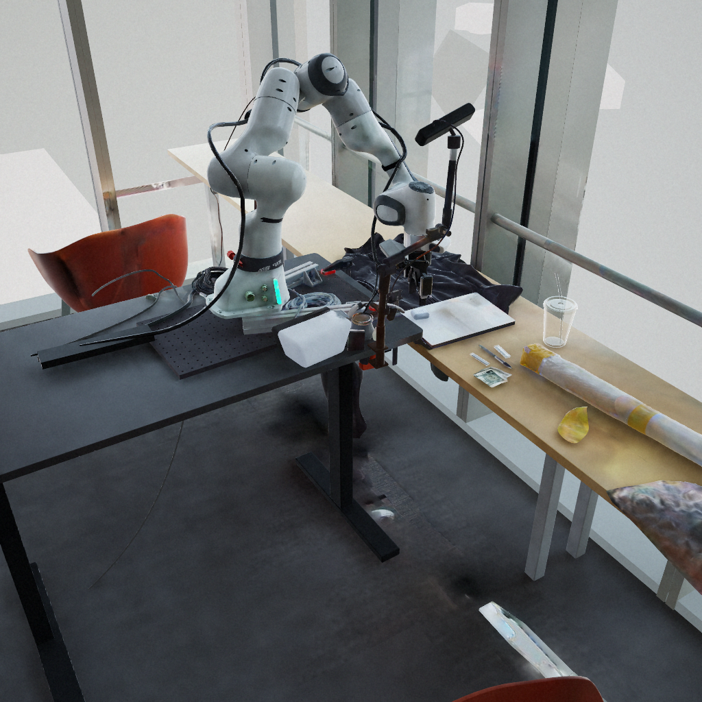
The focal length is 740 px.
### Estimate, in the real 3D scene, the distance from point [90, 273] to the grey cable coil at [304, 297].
Approximately 112 cm.

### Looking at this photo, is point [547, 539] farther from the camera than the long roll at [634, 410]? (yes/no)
Yes.

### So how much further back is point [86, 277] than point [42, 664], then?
Approximately 73 cm.

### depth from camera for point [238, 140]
Approximately 182 cm.

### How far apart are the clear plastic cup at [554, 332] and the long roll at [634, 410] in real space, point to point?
Approximately 39 cm.

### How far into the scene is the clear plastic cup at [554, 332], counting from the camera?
Approximately 208 cm.

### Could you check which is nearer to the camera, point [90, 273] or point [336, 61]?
Point [336, 61].

